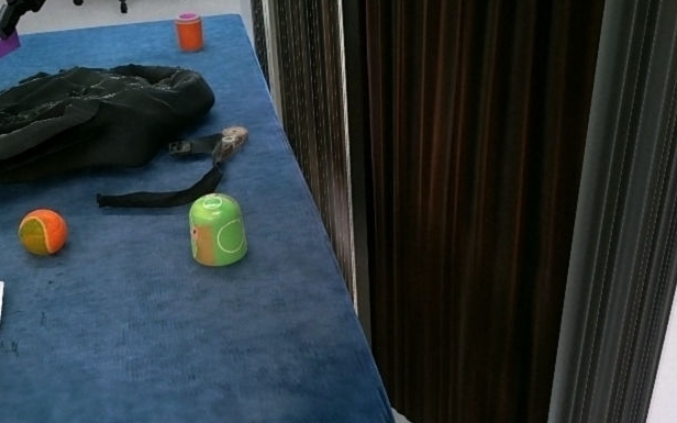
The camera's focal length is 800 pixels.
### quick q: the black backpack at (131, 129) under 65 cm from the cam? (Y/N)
N

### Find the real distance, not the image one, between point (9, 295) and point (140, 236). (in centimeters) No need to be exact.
15 cm

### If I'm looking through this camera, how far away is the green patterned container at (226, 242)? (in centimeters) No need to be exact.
79 cm

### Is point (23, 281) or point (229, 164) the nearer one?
point (23, 281)

